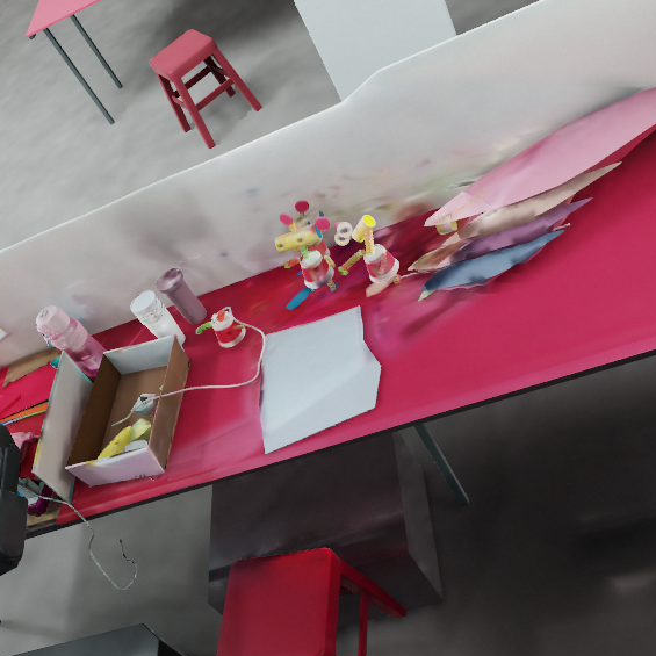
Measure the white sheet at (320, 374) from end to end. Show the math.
True size ≈ 29.5 cm
Edges: (260, 396), (373, 356)
Apparent size = √((373 - 260)² + (396 - 356)²) = 120 px
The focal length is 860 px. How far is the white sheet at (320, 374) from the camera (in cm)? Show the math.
Depth = focal length · true size / apparent size = 860 · 29.5 / 120 = 211.4 cm
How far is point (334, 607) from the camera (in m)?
2.028
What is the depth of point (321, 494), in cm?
238.6
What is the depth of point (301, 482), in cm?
244.4
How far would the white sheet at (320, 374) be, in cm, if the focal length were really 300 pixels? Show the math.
Depth = focal length · true size / apparent size = 300 · 29.5 / 120 = 73.8 cm
